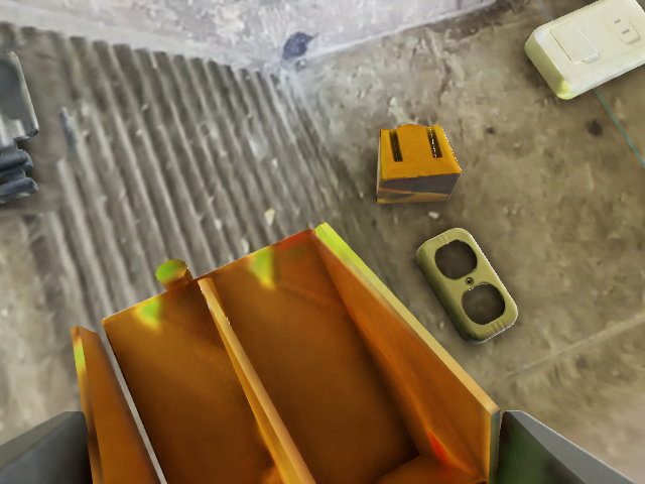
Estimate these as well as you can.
How far back from the lens is the cream double socket cover plate at [443, 285]? Reply in plain English.

The depth is 424 millimeters.

How far back from the lens is the small orange box at [414, 169]? Reply in plain English.

The depth is 413 millimeters.

How far back from the lens is point [7, 147]? Reply in plain English.

The depth is 301 millimeters.

How far back from the lens is point [301, 50]? Reply in plain English.

The depth is 491 millimeters.

How far back from the lens is point [545, 363]? Reply in plain English.

The depth is 430 millimeters.

How far back from the lens is point [286, 86]? Reply in plain English.

The depth is 475 millimeters.

Which one is closer to the lens, point [632, 156] or point [160, 346], in this image? Reply in plain English.

Should be point [160, 346].

need distance the small orange box at [414, 169] to the cream double socket cover plate at [443, 285]
Reply in plain English.

About 89 millimeters.

